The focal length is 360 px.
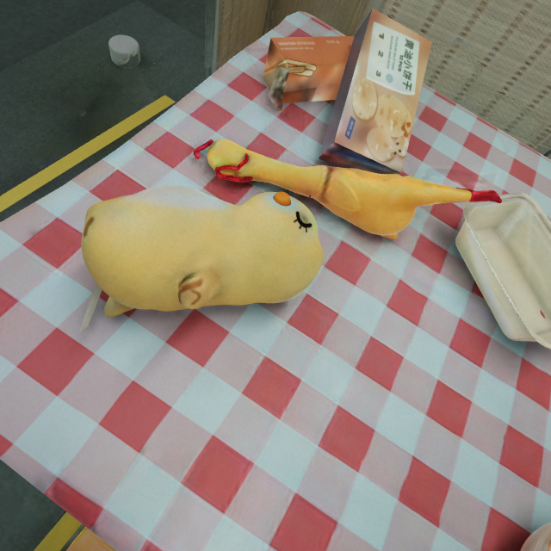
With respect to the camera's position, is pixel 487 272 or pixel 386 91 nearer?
pixel 487 272

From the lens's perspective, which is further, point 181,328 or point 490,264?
point 490,264

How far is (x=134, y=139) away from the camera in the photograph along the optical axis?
1.335 ft

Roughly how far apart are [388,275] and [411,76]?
255mm

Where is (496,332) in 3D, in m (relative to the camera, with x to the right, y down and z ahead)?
(0.248, 0.064, 0.400)

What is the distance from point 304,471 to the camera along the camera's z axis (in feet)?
0.972

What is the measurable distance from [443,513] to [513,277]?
28.5 centimetres

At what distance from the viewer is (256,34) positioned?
1.038m

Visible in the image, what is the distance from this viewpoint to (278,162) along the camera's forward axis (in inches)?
15.61

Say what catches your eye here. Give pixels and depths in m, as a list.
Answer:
- yellow plush toy (188, 245): 0.259 m
- cookie box (378, 49): 0.431 m
- rubber chicken (390, 211): 0.373 m
- orange box (316, 76): 0.467 m

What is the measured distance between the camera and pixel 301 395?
0.324 m

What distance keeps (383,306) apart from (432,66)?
55.9 centimetres

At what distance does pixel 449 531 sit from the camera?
0.301 metres

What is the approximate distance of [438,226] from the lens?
454 mm

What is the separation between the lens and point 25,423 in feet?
0.887

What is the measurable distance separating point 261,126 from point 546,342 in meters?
0.397

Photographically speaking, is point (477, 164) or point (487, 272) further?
point (477, 164)

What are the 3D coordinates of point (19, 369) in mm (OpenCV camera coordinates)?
(-204, 75, 285)
